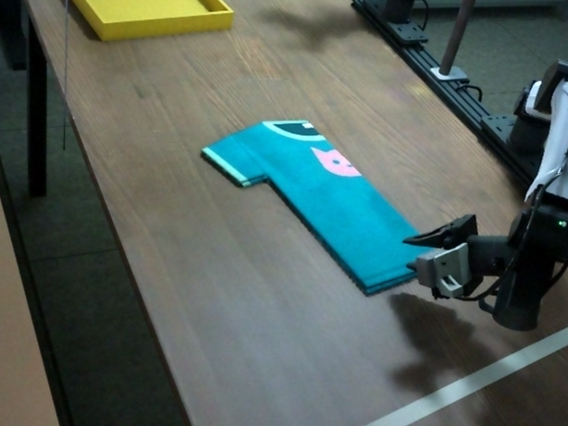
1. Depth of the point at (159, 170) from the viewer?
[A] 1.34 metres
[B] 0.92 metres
[A]
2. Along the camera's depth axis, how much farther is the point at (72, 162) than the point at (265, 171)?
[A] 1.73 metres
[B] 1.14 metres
[B]
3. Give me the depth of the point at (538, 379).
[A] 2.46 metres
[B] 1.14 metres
[B]
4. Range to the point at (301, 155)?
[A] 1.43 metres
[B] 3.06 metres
[A]
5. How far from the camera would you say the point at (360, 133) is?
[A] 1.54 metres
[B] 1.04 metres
[A]
